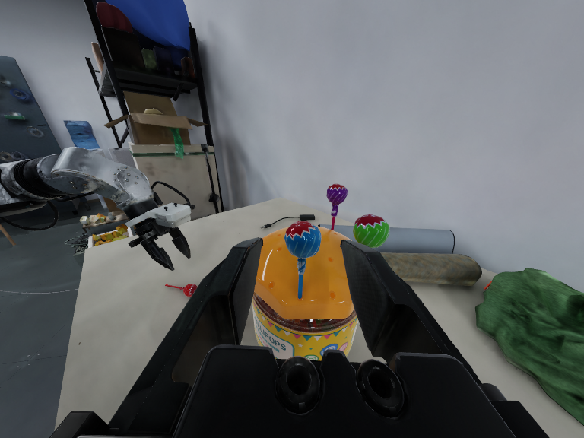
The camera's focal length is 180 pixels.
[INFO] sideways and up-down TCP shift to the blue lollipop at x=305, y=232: Right by 4 mm, up by 1 mm.
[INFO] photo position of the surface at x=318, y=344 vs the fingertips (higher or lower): Lower.
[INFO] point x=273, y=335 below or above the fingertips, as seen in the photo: Below.
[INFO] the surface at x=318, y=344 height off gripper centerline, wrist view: Down by 130 mm.
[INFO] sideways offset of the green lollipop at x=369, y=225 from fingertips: Right by 54 mm.
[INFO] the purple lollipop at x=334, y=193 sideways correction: Right by 48 mm.
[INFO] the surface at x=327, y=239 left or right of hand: Right.
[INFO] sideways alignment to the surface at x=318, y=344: Right by 22 mm.
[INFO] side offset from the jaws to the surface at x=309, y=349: Right by 13 mm.
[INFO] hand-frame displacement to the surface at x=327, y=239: Right by 34 mm, down by 49 mm, forward by 84 mm.
